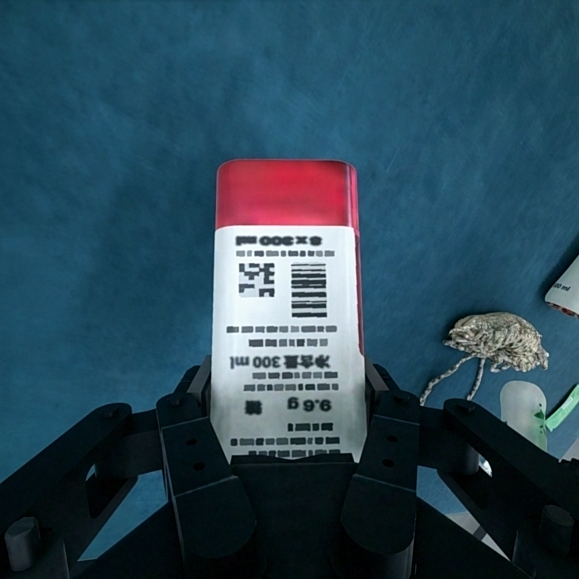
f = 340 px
1. Depth check: which is nearer the camera, the spot at (8, 341) or the spot at (534, 184)? Answer in JSON.
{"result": "spot at (8, 341)"}
2. Assess if the spot at (501, 430) is at a larger distance from the camera than the spot at (391, 363). Answer in JSON.
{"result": false}
3. From the spot at (8, 341), how far is the coiled rope at (507, 337)? (Unit: centimetres) No need to be exact. Answer in JSON.
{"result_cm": 43}
4. So how much further back is the spot at (469, 230) than the spot at (92, 278), then? (Unit: centimetres) No need to be exact. Answer in JSON.
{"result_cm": 13}
5. hey which is further back, the spot at (278, 133) or the coiled rope at (507, 337)
Answer in JSON.
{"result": "coiled rope at (507, 337)"}
6. how far between the spot at (534, 184) and the spot at (501, 430)
(Unit: centimetres) No need to be exact. Answer in JSON.
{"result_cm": 35}
7. How far off is the spot at (469, 230) from the spot at (92, 278)? (Unit: centimetres) No need to be exact. Answer in JSON.
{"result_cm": 32}
